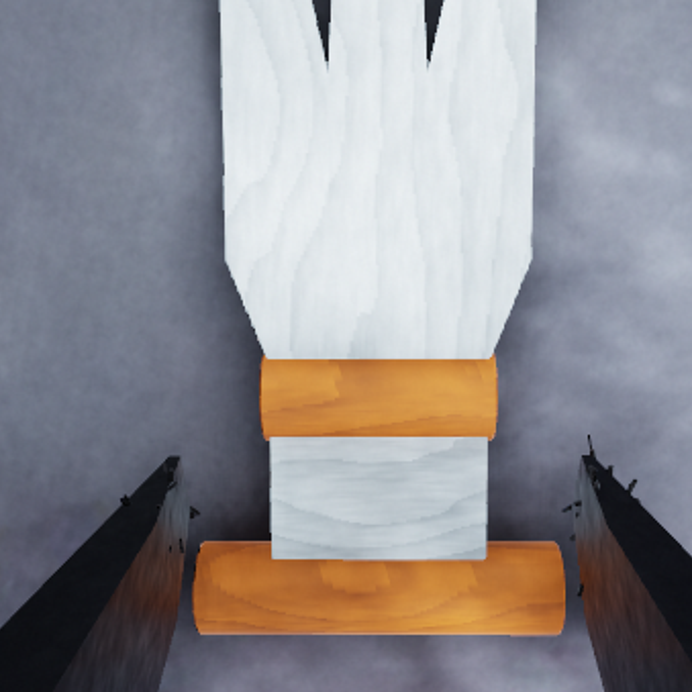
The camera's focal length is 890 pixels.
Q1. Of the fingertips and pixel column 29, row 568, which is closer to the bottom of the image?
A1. Pixel column 29, row 568

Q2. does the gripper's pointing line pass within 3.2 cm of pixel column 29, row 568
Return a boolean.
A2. False

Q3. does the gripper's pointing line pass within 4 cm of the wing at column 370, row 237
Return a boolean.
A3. True

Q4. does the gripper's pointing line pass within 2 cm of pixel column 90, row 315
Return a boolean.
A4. False

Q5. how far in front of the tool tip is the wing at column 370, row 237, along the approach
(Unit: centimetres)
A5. 2.6 cm

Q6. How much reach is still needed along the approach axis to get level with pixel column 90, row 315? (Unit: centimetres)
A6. 2.9 cm

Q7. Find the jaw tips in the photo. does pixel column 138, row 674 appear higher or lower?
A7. Lower

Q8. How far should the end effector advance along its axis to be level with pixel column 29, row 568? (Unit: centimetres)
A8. 0.9 cm

